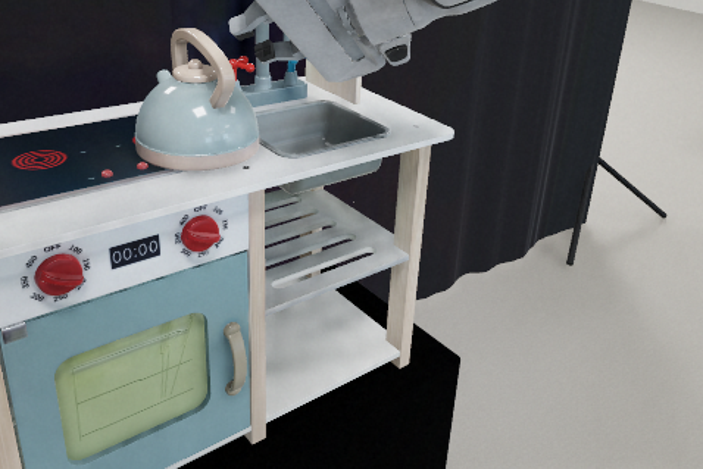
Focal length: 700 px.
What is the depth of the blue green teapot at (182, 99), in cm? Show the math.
Physical span ≈ 10.3 cm
Edge pixels: (145, 99), (246, 99)
Apparent span = 246 - 145 = 101 px
Distance from the camera = focal length · physical span / apparent span = 700 · 10.3 / 101 = 71.4 cm
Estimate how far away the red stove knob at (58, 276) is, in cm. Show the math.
Physical span ≈ 3.7 cm
Edge pixels: (49, 257), (67, 292)
Apparent span = √((67 - 49)² + (292 - 257)²) = 39 px
Distance from the camera = focal length · physical span / apparent span = 700 · 3.7 / 39 = 66.4 cm
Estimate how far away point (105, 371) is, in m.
0.715
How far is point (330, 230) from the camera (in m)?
1.003
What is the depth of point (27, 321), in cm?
63.4
